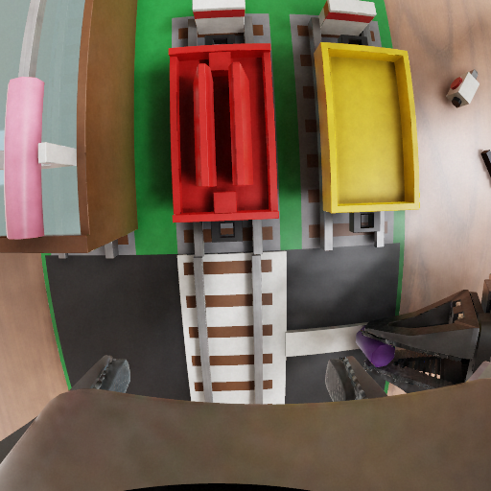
The arm brings its fingertips to the yellow wagon at (373,125) by translating the gripper 85mm to the right, 68mm up and 111mm forward.
The off-center distance of the small white block at (457,95) from the gripper centerline is 175mm to the right.
The end effector points straight at the pink rod after shifting 81mm to the left and 89mm up.
The left/right displacement of pixel (222,151) relative to the tool tip is 4mm to the left.
The camera is separated from the pink rod by 109mm.
In the wrist view, the vertical jog that puts the tool tip in line with the small white block at (457,95) is 90mm up.
The fingertips would come level with the small white block at (457,95) after a forward move of 152mm.
